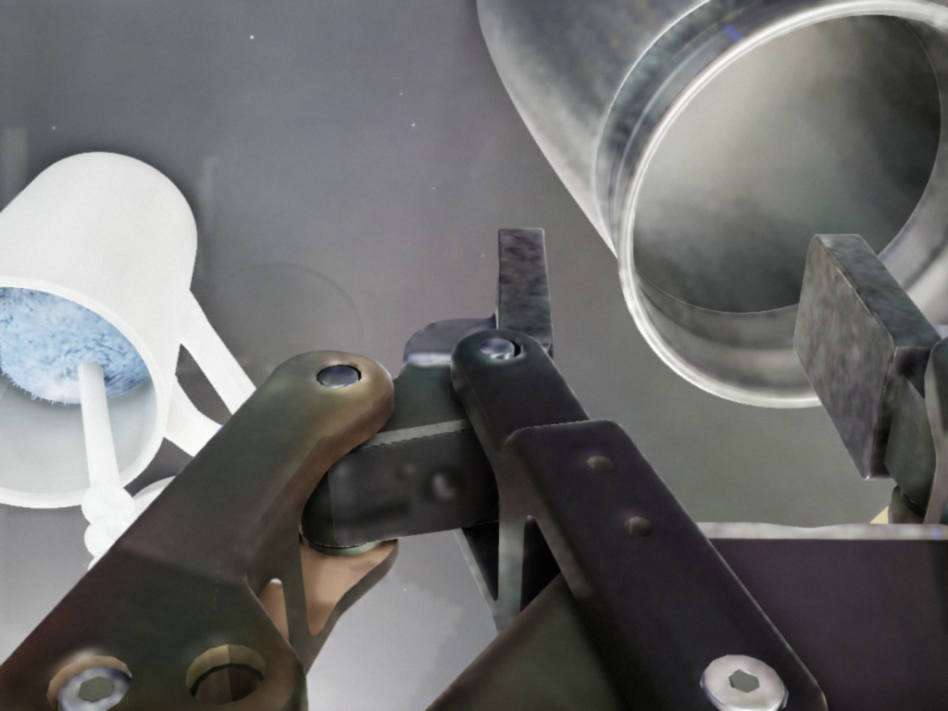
In the camera picture, the vertical way to aim at the white mug near (139, 280) is down.
Lining my fingers up with the surface at (832, 111) takes a sideways move of 68 mm right.
Reaching the surface at (685, 96) means the fingers travel 5 mm right, 21 mm up and 30 mm forward.
The gap from the gripper tips to the surface at (295, 165) is around 283 mm.
